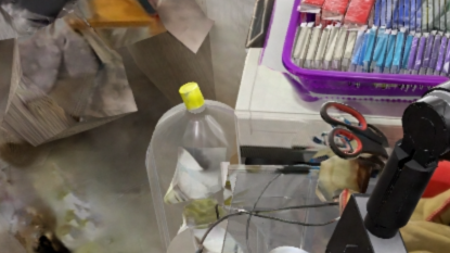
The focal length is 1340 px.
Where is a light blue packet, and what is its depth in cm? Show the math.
Position in the image: (365, 58)
Edge pixels: (354, 45), (409, 55)
Size in the image = √((409 - 354)² + (55 - 45)²) = 56 px
Actual size ≈ 7.7 cm
Distance from the camera = focal length · actual size / size in the image = 1340 · 7.7 / 56 = 184.2 cm
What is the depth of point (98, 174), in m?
3.390
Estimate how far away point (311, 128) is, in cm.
186.7
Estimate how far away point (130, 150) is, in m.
3.437
